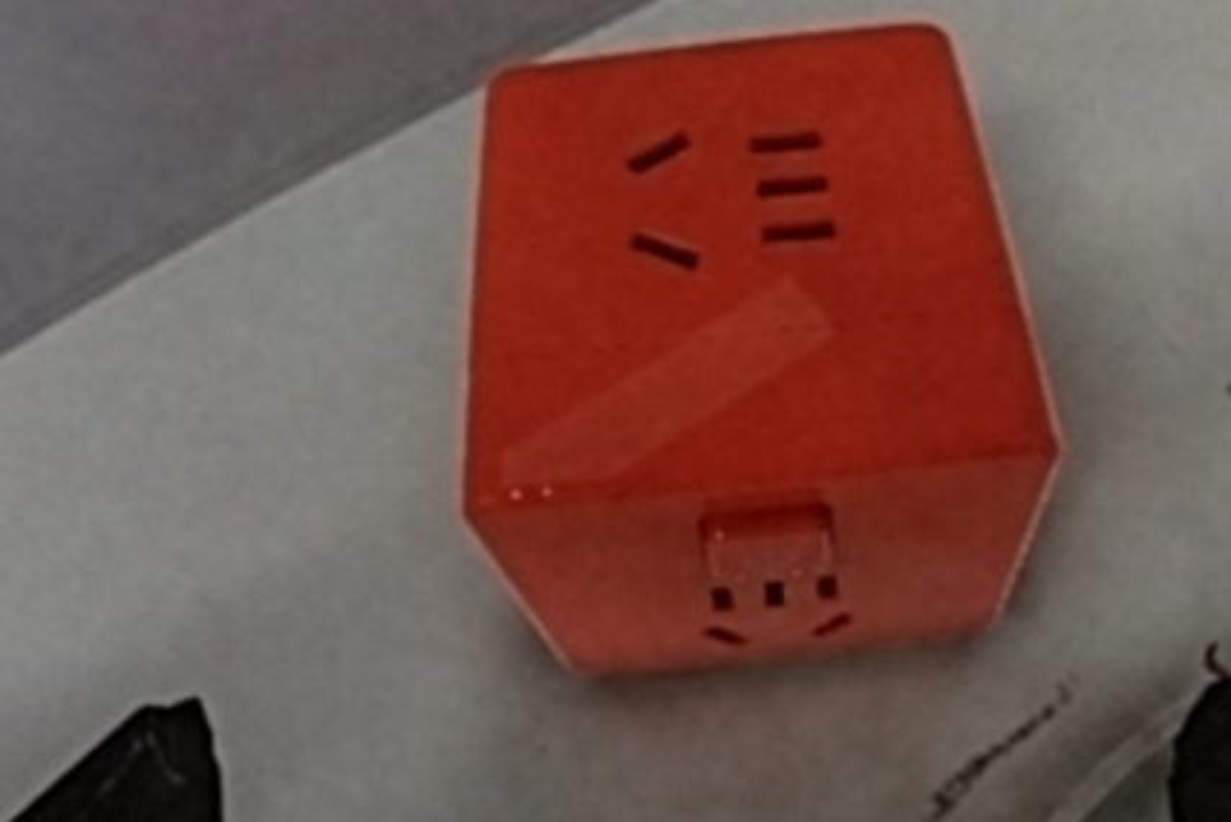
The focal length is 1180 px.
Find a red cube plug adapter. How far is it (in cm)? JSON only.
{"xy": [762, 451], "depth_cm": 10.9}
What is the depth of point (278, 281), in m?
0.200
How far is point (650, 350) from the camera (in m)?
0.116
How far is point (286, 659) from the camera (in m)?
0.159
